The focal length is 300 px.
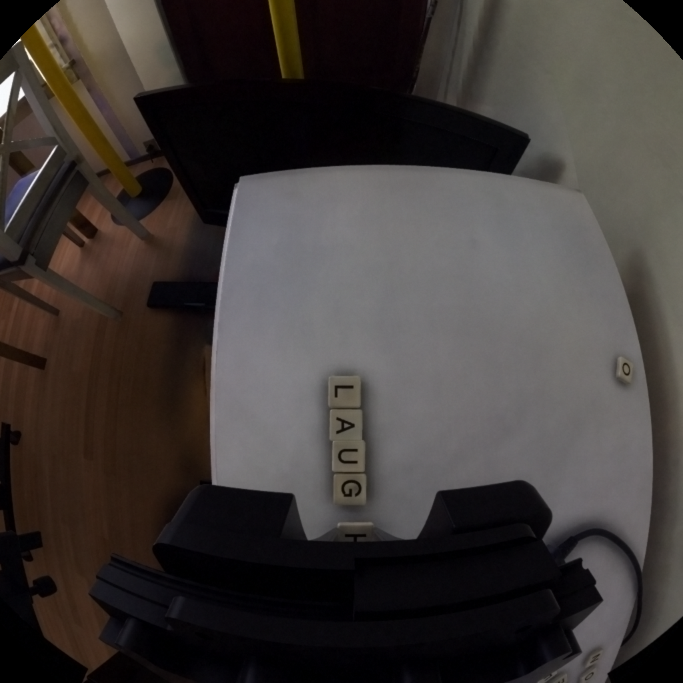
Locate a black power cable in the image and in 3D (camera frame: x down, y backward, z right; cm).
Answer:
(561,549), at (14.1, -13.3, 14.9)

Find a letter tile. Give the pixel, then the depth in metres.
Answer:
(342, 427), 0.171 metres

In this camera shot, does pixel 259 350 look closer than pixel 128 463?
Yes

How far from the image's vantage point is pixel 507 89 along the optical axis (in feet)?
1.418

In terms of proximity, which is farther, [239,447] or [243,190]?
[243,190]

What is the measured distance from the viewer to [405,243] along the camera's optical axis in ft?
0.687

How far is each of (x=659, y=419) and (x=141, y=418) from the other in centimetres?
113.5

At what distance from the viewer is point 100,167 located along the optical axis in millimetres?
1062

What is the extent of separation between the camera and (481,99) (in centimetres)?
55.5

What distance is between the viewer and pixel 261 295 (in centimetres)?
20.0

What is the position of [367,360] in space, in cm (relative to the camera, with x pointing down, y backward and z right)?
(1.2, -18.6, 1.6)

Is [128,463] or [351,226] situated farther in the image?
[128,463]

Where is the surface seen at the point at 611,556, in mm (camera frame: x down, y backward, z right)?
(178, -134, 223)

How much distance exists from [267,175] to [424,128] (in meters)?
0.330

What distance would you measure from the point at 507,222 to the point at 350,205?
0.435 feet

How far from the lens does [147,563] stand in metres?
0.637

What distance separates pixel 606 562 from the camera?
0.133 metres

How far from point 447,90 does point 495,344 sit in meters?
1.068

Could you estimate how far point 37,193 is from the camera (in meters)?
0.419
